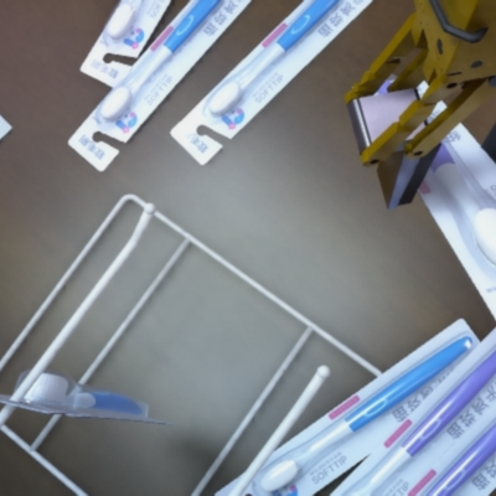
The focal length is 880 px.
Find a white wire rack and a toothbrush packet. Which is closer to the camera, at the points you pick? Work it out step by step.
White wire rack: pixel (99, 288), depth ≈ 39.6 cm
Toothbrush packet: pixel (253, 92), depth ≈ 70.7 cm
Compare the depths: 39.6 < 70.7
Closer to the camera: white wire rack
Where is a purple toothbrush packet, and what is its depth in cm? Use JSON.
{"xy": [490, 220], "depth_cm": 36.2}
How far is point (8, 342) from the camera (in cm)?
70.0
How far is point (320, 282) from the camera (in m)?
0.671
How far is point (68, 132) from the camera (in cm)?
72.7
